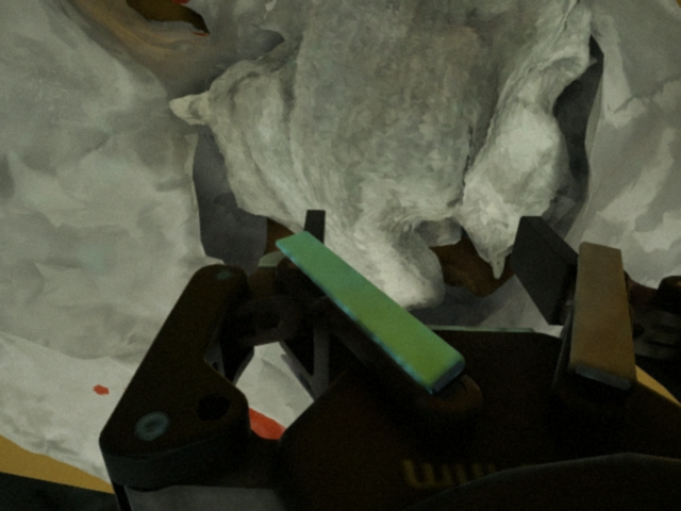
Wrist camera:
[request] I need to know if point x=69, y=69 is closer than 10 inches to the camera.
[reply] yes
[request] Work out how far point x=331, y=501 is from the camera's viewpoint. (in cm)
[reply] about 6.6 centimeters
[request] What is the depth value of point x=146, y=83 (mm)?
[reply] about 187 millimeters
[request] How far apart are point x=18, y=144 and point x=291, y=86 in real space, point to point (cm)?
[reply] about 11.1 centimeters
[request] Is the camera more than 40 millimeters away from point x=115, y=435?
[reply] yes
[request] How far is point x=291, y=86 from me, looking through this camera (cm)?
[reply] about 18.5 centimeters
